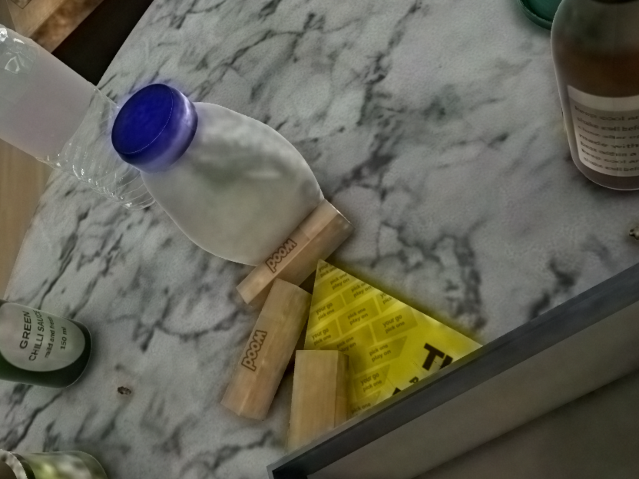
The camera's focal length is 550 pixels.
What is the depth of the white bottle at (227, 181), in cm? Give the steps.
Actual size ~ 7.1 cm
Endpoints: (181, 230), (276, 131)
Apparent size = sqrt((276 - 181)**2 + (230 - 131)**2) = 137 px
Distance = focal length * actual size / apparent size = 550 * 7.1 / 137 = 28.5 cm
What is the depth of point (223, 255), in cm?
30.5
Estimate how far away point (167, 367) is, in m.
0.36
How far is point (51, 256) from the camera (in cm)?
46.8
